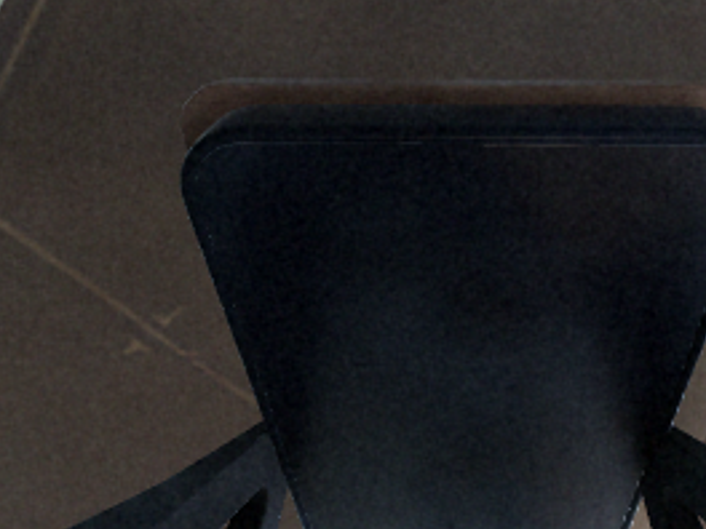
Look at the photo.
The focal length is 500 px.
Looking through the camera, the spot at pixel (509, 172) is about 62 millimeters away.
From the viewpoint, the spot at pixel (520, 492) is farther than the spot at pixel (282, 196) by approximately 37 millimeters.
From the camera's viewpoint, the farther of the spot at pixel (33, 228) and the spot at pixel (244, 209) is the spot at pixel (33, 228).
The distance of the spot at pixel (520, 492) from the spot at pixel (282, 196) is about 84 millimeters.
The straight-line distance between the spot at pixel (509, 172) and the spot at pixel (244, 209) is 36 millimeters.
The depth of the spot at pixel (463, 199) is 66 millimeters.
